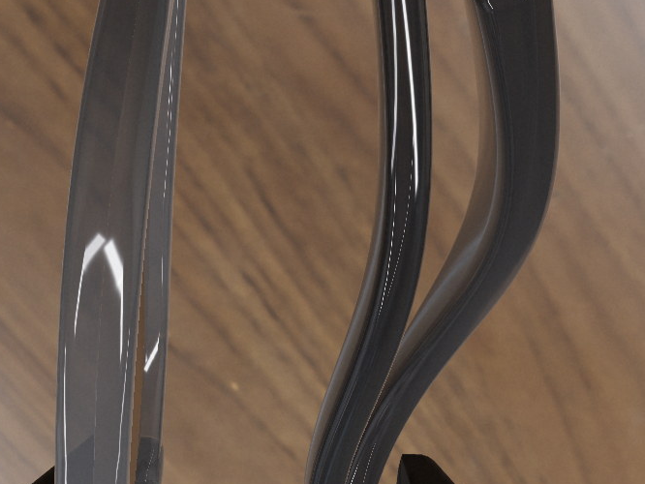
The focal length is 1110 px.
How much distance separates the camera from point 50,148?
9.50 inches

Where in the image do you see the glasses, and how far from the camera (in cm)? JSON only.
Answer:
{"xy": [130, 105], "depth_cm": 5.5}

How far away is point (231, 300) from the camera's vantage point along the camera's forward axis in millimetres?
262

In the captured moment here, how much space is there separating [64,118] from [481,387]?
11.9 cm

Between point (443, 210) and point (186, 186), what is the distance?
0.189 ft

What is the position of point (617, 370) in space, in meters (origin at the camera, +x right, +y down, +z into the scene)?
(0.070, 0.030, 0.270)

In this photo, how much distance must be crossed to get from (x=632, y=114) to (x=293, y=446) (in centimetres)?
11.8

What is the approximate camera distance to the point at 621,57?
0.228m

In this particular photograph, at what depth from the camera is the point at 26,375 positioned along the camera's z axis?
0.275 m

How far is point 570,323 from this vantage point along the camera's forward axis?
26.3cm

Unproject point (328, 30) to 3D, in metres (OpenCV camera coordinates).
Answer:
(0.001, -0.044, 0.226)

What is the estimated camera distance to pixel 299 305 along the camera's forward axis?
262 mm

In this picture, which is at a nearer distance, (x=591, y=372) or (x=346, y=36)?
(x=346, y=36)

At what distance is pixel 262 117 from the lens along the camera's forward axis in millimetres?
237

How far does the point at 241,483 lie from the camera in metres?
0.292

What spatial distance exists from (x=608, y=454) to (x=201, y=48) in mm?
145
